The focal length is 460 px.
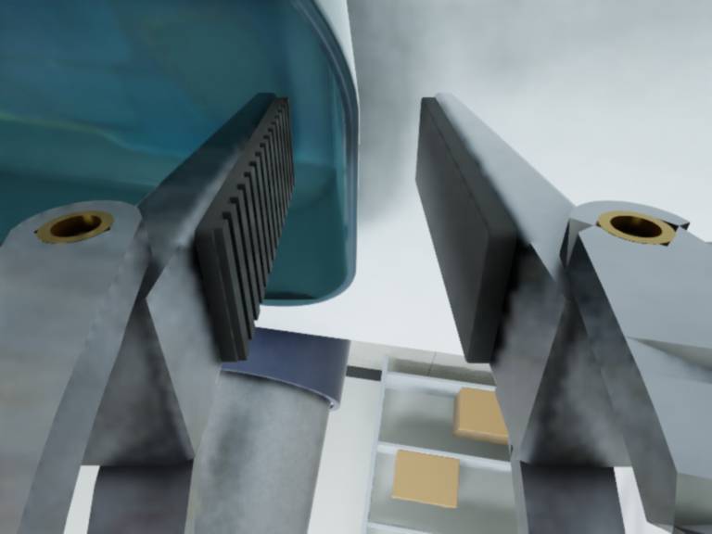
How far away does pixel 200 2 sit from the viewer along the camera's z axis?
0.451ft

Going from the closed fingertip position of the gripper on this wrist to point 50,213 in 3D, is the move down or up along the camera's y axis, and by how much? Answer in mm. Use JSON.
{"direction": "down", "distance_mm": 24}

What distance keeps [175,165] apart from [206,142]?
0.498 ft

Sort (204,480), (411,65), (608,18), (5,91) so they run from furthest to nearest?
1. (204,480)
2. (5,91)
3. (411,65)
4. (608,18)

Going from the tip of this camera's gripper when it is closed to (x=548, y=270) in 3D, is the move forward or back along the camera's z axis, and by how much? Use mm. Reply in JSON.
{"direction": "back", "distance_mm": 65}

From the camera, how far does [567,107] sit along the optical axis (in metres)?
0.15

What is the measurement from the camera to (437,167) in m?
0.08

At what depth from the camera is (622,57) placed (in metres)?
0.14

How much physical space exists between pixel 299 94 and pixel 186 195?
0.386 ft

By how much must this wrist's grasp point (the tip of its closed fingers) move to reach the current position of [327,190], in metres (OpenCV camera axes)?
(-0.012, -0.004, 0.088)

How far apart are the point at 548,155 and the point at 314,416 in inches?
13.84

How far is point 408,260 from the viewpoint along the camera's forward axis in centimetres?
26.3

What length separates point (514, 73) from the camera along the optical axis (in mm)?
145

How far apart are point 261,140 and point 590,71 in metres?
0.12

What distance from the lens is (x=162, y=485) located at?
49 mm

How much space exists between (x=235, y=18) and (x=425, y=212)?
0.307 feet

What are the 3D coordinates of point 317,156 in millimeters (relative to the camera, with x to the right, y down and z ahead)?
(-16, -45, 187)

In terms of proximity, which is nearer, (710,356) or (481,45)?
(710,356)

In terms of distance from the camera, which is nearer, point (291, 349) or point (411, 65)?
point (411, 65)

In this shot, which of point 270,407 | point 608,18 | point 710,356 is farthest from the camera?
point 270,407

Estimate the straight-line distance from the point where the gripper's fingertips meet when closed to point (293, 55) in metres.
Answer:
0.06

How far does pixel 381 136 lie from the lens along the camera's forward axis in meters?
0.18

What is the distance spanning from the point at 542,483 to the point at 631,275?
2.7 centimetres

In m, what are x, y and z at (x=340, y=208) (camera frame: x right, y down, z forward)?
(-0.006, -0.023, 0.176)

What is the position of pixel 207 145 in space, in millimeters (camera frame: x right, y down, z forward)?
(-23, -19, 72)

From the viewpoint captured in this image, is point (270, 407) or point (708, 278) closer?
point (708, 278)

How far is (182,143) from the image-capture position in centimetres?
19.8
